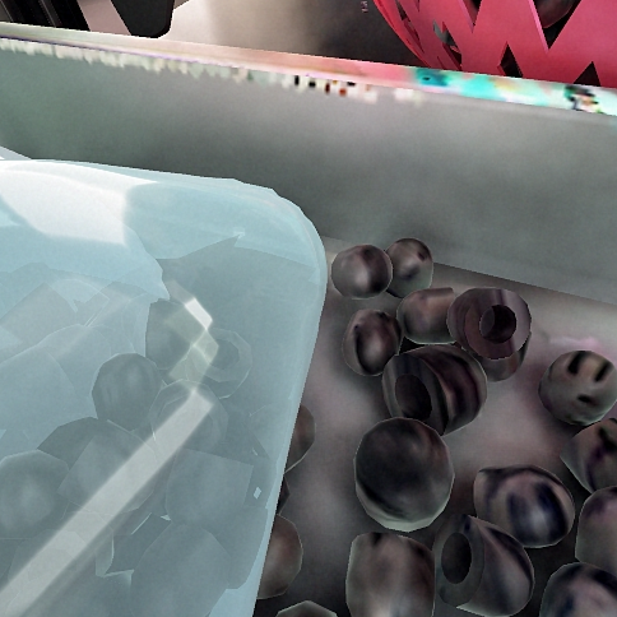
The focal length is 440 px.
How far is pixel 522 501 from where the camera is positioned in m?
0.07

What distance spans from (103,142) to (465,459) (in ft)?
0.49

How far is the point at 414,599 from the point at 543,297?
8.0cm

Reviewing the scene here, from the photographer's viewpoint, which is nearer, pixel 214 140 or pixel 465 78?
pixel 465 78

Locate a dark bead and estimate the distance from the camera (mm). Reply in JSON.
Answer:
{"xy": [416, 485], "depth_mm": 72}

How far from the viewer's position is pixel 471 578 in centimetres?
6.5

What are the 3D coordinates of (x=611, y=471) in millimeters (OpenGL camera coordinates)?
(51, -28, -74)

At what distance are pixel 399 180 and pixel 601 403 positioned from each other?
67mm

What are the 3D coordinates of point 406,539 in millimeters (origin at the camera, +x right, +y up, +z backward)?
(15, -35, -66)

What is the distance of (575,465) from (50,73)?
0.18 metres

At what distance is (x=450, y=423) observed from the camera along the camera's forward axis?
8.1 centimetres

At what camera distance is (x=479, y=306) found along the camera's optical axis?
0.08 m

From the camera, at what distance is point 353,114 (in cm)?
10.7

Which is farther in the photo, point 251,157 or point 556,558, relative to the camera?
point 251,157

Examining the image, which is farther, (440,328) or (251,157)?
(251,157)

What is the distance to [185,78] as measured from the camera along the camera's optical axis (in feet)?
0.40

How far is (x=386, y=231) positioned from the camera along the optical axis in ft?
0.41

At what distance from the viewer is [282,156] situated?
0.12 metres
